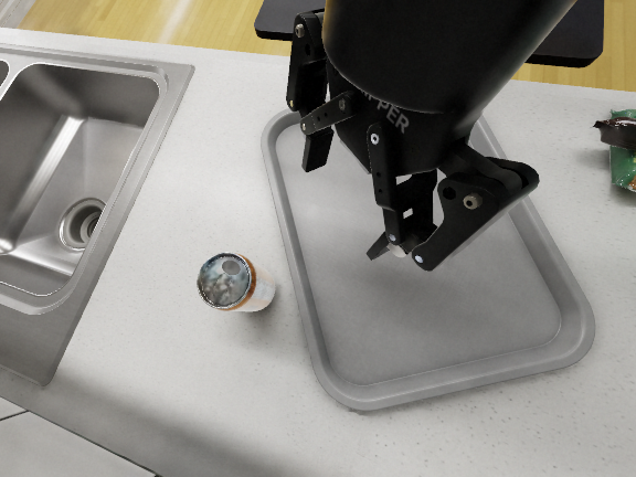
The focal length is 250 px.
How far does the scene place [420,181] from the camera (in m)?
0.145

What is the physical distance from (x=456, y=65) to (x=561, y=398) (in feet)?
1.223

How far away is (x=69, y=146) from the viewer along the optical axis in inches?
22.16

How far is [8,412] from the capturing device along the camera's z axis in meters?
0.283

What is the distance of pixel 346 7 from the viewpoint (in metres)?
0.079

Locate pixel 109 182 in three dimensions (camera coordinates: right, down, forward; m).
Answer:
(-0.479, -0.128, 0.535)

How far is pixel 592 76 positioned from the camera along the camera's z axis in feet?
4.601

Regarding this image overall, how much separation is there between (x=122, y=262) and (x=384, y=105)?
0.410m

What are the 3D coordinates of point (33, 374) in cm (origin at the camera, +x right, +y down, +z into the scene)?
(-38.8, 18.5, 30.8)

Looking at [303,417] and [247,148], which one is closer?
[303,417]

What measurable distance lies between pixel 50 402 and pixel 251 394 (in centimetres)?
27.5

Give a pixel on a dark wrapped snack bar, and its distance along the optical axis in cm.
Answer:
[624, 134], 32.2 cm

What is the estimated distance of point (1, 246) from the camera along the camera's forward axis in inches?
19.24

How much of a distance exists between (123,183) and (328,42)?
1.450 feet

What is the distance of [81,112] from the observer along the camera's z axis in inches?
22.76

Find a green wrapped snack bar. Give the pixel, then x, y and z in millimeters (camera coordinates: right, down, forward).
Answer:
(633,166), at (362, -85, 336)

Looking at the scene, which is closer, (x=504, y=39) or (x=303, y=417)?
(x=504, y=39)

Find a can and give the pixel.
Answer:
(228, 286)

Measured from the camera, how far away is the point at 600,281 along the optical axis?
1.067 feet

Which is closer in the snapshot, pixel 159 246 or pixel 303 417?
pixel 303 417
